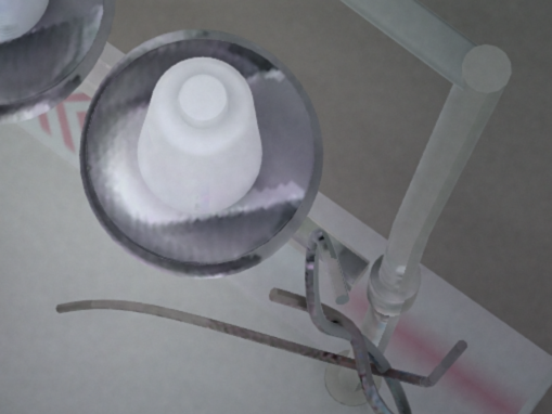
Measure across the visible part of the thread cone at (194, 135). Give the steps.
Real span ≈ 5.6 cm
Opposite edges: (139, 135), (258, 135)
Span in pixels = 258 - 139 = 119 px
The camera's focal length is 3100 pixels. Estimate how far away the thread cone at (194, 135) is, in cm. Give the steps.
Distance from the camera = focal length · real span / span in pixels = 3100 · 5.6 / 119 = 145.9 cm
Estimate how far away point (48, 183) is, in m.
1.74
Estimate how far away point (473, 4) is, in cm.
257.3
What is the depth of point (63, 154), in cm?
174.2
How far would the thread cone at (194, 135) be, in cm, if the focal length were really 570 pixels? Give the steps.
Distance from the camera = focal length · real span / span in pixels = 570 · 5.6 / 119 = 26.8 cm
